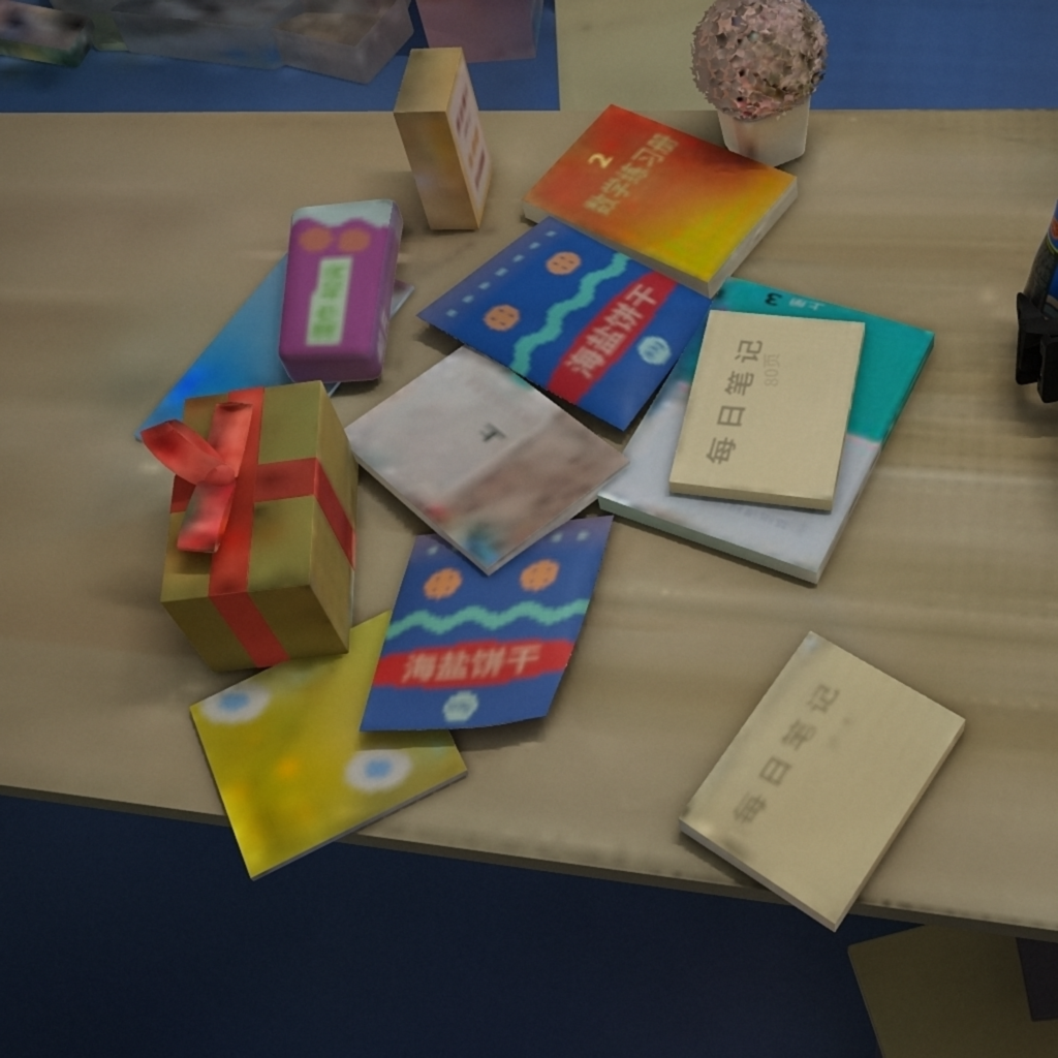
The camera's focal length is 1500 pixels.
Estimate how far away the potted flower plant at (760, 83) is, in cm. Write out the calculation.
Physical span ~ 11.7 cm
Endpoints: (696, 83), (818, 83)
Span in pixels = 818 - 696 = 122 px
Distance = focal length * physical span / span in pixels = 1500 * 11.7 / 122 = 143.9 cm
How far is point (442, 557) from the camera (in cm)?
129.4
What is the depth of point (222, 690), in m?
1.28
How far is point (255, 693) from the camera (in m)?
1.27
